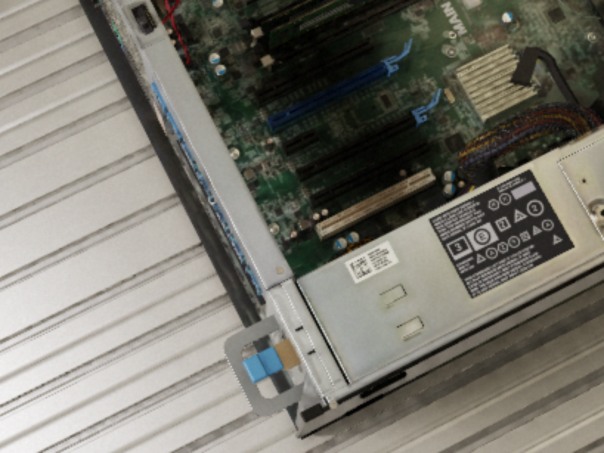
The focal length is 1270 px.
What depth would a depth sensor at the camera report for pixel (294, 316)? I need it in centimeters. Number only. 67.8
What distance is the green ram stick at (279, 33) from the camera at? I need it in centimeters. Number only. 81.7
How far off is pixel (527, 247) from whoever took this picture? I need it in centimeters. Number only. 69.3
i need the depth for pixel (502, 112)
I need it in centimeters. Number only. 86.2
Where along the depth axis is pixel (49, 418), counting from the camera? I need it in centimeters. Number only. 83.4
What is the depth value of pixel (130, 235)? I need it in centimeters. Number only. 86.1
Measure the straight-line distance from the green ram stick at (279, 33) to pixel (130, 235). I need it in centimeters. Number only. 17.2
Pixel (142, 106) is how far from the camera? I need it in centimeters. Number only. 87.6
